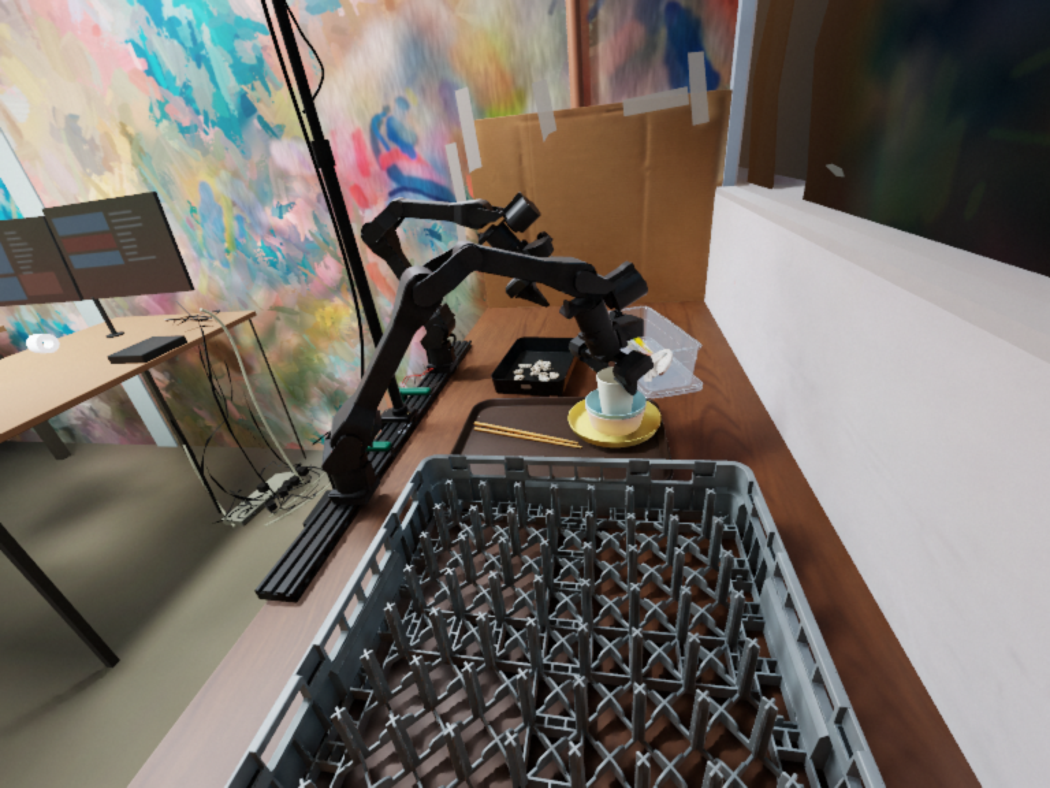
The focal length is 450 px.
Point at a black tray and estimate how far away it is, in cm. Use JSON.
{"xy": [536, 353], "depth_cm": 129.3}
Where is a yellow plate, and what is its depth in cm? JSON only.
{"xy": [650, 416], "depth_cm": 93.5}
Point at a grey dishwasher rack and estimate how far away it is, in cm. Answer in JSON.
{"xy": [736, 497], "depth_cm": 64.7}
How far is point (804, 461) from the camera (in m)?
0.75
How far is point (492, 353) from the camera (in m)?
1.33
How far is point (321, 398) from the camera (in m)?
2.19
